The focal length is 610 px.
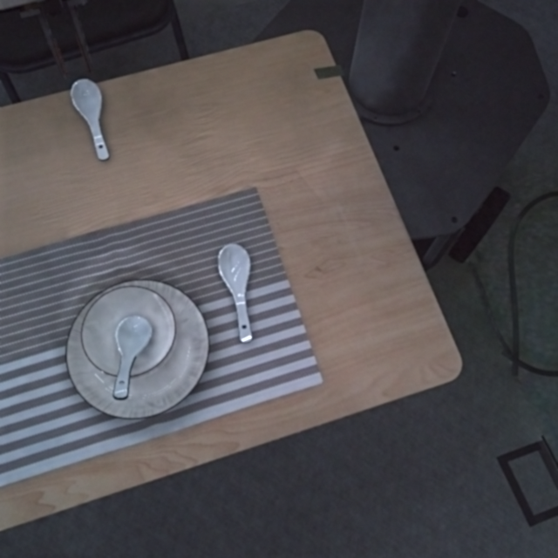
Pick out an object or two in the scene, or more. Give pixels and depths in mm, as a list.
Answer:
- white soup spoon (85, 101): 931 mm

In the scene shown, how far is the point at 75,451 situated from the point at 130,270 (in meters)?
0.25

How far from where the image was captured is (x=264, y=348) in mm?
808

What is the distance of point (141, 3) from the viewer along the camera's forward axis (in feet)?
3.97

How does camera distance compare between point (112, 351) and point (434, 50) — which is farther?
point (434, 50)

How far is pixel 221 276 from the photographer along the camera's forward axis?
0.84 metres

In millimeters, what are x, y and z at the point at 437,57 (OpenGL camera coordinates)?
(283, 395, -1087)

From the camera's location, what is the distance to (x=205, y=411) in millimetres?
778

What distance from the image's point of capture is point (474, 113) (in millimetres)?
1223

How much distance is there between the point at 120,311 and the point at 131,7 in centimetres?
72.2

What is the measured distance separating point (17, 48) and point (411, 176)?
799 mm

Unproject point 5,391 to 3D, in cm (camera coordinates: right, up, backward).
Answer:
(-35.2, -14.4, -78.3)

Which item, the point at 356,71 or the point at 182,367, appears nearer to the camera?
the point at 182,367

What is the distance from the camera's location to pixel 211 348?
80.6cm

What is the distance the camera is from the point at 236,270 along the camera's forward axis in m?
0.84

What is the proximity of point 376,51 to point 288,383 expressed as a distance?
0.61 m

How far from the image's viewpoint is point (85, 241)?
855 mm

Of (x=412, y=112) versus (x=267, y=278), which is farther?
(x=412, y=112)
